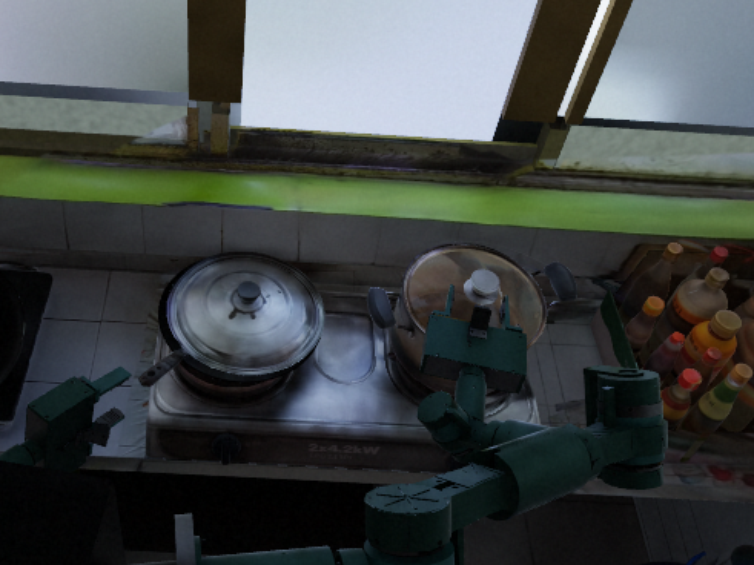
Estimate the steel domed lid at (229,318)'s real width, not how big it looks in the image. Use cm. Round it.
Roughly 29 centimetres
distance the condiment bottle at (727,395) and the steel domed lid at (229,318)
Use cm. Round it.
Roughly 86 centimetres
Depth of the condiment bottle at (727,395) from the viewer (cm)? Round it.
Roughly 148 centimetres
